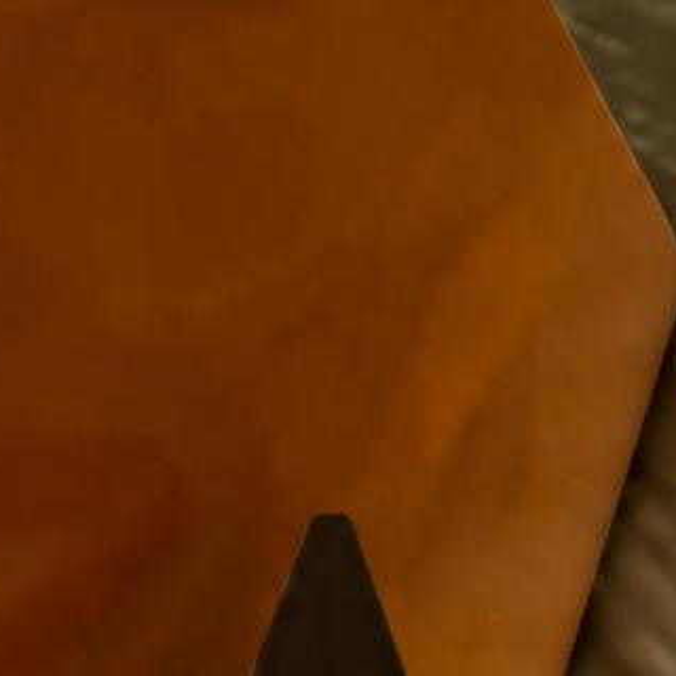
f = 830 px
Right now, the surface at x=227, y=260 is four centimetres from the gripper tips.
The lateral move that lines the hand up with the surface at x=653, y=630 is eight centimetres to the right.
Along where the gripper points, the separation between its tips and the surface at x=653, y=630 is six centimetres.
